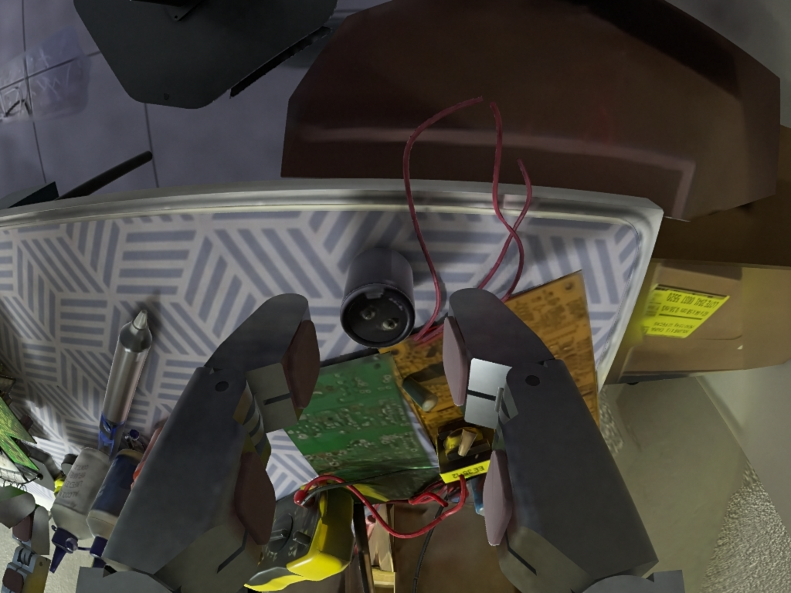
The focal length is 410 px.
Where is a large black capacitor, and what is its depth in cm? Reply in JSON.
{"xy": [381, 306], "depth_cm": 17.9}
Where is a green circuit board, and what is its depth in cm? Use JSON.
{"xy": [18, 427], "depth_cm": 25.1}
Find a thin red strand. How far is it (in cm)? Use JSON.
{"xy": [475, 102], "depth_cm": 14.4}
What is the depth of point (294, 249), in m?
0.207
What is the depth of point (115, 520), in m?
0.249
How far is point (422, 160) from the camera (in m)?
0.300
